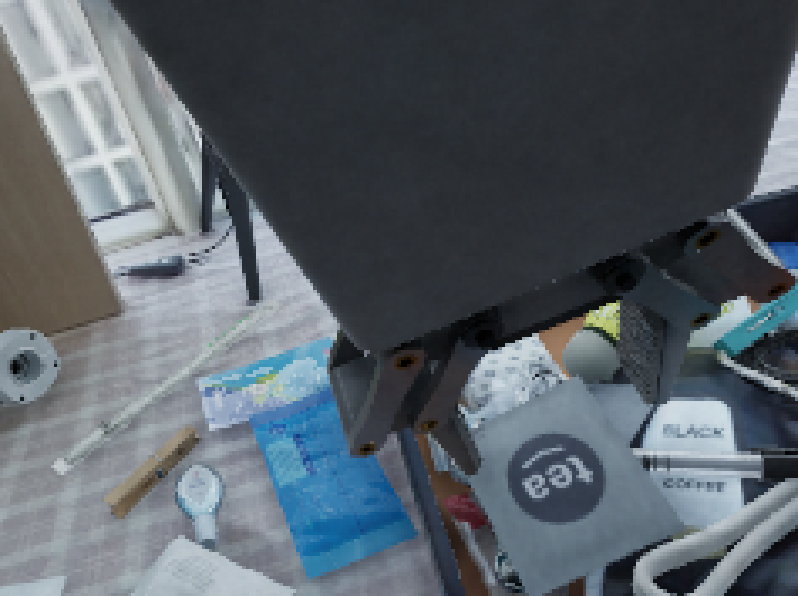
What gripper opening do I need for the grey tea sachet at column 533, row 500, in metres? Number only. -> 0.065
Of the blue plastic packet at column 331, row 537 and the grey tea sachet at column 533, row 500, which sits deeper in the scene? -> blue plastic packet
